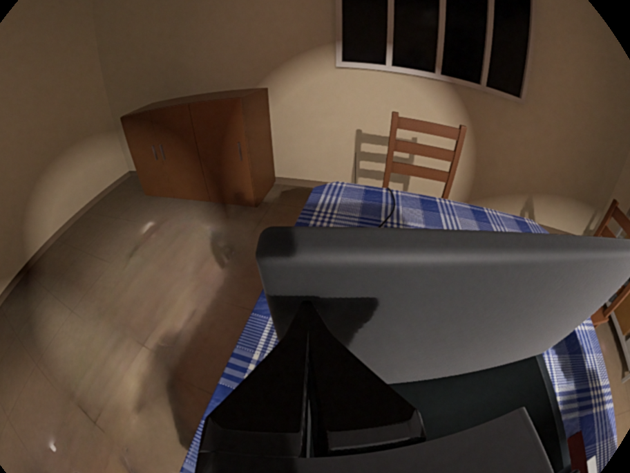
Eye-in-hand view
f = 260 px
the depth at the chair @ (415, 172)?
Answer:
The estimated depth of the chair @ (415, 172) from the camera is 48.8in.
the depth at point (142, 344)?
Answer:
The estimated depth of point (142, 344) from the camera is 43.1in.
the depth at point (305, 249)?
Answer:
The estimated depth of point (305, 249) from the camera is 3.7in.
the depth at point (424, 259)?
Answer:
The estimated depth of point (424, 259) from the camera is 3.7in.
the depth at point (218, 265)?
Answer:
The estimated depth of point (218, 265) from the camera is 61.7in.
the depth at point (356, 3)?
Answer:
The estimated depth of point (356, 3) from the camera is 48.6in.
